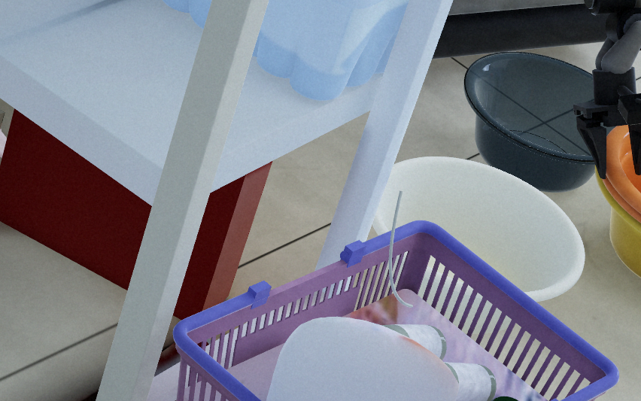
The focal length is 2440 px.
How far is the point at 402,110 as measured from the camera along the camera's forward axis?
2818 mm

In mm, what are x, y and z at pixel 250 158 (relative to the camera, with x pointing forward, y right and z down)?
(2677, -76, -46)

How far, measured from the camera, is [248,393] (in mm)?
2527

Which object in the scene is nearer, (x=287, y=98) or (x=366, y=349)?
(x=366, y=349)

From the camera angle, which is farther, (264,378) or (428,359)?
(264,378)

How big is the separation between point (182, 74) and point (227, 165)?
14.7cm

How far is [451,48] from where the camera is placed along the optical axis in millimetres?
3567

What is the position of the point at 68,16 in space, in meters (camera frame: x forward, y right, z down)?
(2.760, -0.285, -0.208)

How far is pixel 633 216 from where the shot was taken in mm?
3252

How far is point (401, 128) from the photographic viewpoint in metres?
2.84

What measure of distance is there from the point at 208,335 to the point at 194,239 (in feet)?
0.41

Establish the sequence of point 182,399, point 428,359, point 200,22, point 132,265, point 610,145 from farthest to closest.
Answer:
point 610,145 > point 132,265 > point 200,22 > point 182,399 > point 428,359

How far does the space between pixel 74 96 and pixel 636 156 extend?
3.142 feet

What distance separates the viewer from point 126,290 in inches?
118.93

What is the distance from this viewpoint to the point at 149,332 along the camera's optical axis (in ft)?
8.55

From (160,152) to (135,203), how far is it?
1.220 feet

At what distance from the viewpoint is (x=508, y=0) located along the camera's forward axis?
11.736 ft
